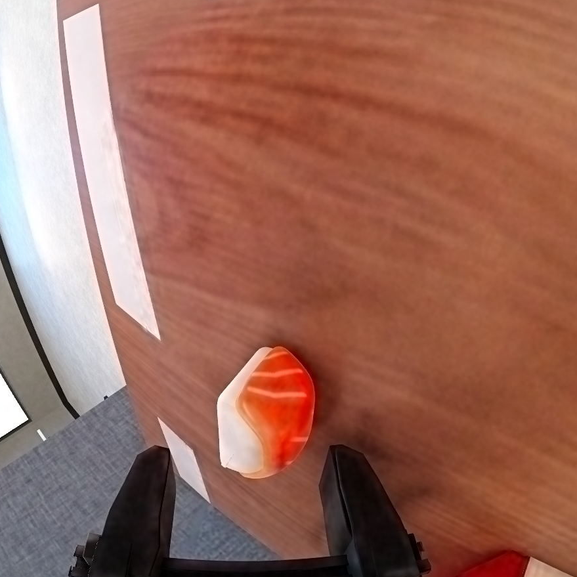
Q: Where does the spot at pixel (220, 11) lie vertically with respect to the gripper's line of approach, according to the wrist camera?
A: 14.1 centimeters up
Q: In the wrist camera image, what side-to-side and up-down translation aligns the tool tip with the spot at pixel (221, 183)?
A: 0.9 centimeters to the left; 8.9 centimeters up
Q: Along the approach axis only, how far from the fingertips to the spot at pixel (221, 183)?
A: 3.4 centimeters
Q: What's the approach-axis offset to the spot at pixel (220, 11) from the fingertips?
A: 2.4 centimeters
